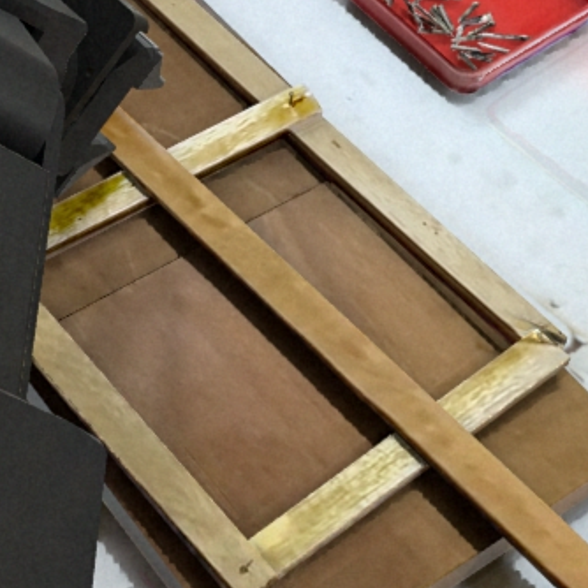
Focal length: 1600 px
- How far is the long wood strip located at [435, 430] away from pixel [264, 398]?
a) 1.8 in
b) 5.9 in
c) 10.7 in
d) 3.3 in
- d
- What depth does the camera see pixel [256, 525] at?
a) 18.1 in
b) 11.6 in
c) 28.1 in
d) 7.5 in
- c
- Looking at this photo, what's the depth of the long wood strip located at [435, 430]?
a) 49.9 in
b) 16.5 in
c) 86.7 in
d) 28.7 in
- d
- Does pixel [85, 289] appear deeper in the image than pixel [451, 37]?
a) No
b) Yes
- a
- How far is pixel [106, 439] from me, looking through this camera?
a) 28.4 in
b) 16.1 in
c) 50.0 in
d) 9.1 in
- a
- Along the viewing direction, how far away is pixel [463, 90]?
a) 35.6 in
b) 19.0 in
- a
